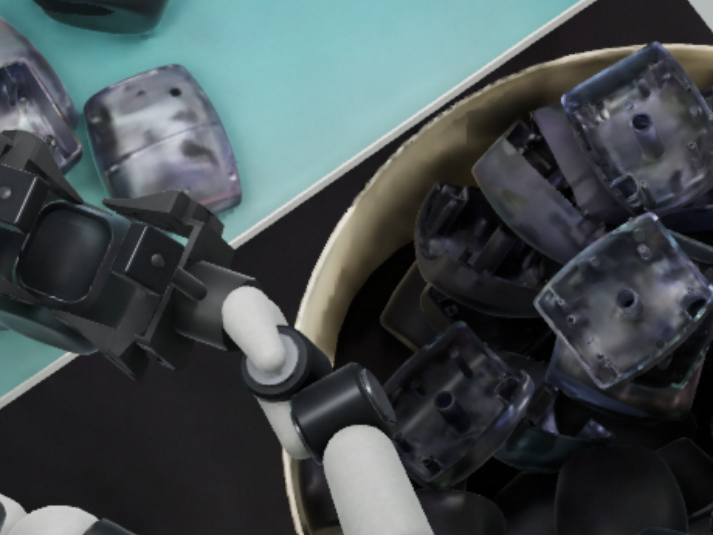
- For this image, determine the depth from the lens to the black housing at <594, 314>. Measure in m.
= 4.81
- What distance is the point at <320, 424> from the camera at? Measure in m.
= 4.34
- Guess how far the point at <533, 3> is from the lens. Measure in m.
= 4.81
